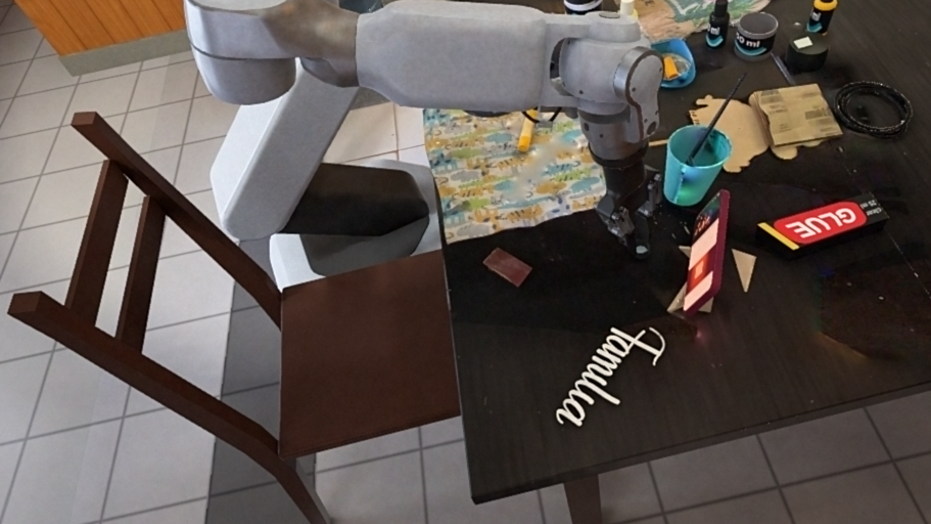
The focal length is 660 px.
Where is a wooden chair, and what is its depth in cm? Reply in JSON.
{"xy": [361, 330], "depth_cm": 129.3}
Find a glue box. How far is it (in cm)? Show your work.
Position in the image: (808, 234)
Opposite edges: (765, 245), (883, 211)
Span in pixels = sqrt((883 - 765)^2 + (245 - 211)^2) = 123 px
Real span: about 15.6 cm
Distance = focal length * real span / span in pixels = 660 * 15.6 / 123 = 83.7 cm
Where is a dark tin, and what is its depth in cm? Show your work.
Position in the image: (812, 44)
Opposite edges: (803, 72), (811, 31)
Span in pixels = sqrt((811 - 803)^2 + (72 - 31)^2) = 42 px
Real span: about 6.9 cm
Distance = focal length * real span / span in pixels = 660 * 6.9 / 42 = 108.4 cm
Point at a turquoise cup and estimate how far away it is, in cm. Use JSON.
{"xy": [690, 188], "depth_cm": 89.6}
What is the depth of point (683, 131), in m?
0.901
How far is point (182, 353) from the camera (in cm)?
184.0
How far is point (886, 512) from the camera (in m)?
1.391
